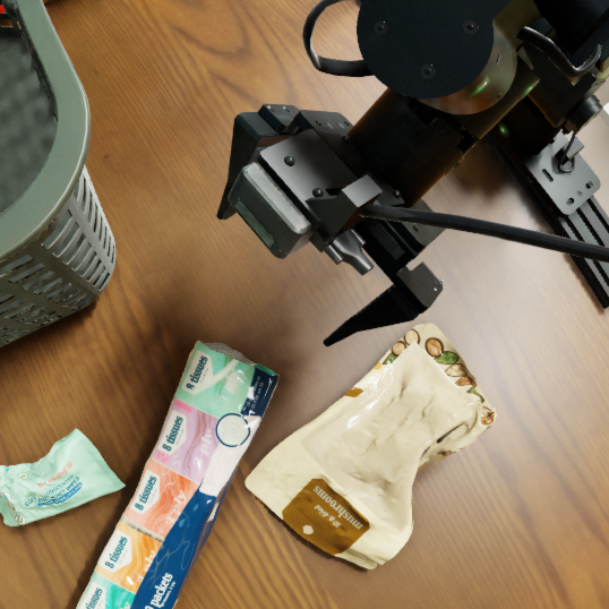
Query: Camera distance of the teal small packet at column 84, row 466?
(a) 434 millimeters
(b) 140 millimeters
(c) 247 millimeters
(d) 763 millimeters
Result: (a) 434 millimeters
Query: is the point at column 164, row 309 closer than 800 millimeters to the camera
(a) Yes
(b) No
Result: (a) Yes
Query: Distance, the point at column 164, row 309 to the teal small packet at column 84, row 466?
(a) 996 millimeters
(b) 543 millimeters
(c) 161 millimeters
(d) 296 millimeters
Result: (c) 161 millimeters
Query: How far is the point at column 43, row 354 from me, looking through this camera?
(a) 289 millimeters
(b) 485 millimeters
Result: (b) 485 millimeters
